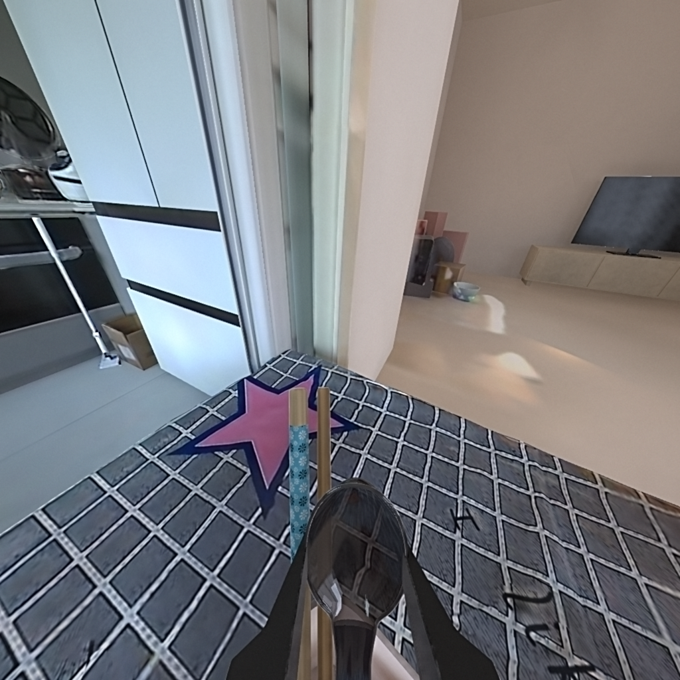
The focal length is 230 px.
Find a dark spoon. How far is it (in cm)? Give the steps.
Pixel: (341, 526)
Endpoints: (308, 584), (402, 574)
Span in pixels = √((402 − 308)² + (584 − 574)²) = 95 px
Real span ≈ 3.2 cm
Distance from the camera = focal length × real span / span in pixels = 230 × 3.2 / 95 = 7.7 cm
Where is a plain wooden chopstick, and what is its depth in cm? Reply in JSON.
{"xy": [325, 429], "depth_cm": 11.2}
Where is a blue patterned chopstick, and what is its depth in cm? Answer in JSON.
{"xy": [300, 481], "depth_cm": 10.5}
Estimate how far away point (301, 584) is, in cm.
6.5
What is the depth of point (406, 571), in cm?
7.0
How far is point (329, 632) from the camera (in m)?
0.102
